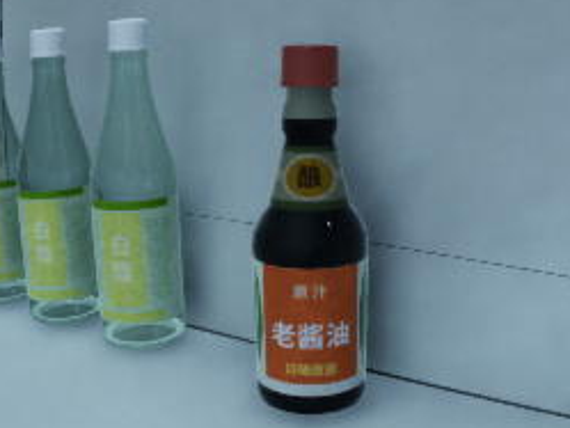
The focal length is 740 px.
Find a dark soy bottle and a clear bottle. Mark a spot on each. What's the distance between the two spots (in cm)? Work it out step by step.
Dark soy bottle: at (294, 303), depth ≈ 42.2 cm
Clear bottle: at (149, 179), depth ≈ 50.0 cm
Gap across the image ≈ 13.8 cm
Depth gap = 50.0 - 42.2 = 7.8 cm
Total distance = √(gap across the image² + depth gap²) = √(13.8² + 7.8²) = 15.9 cm
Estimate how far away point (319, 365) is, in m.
0.43
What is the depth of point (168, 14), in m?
0.52
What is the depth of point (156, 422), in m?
0.44
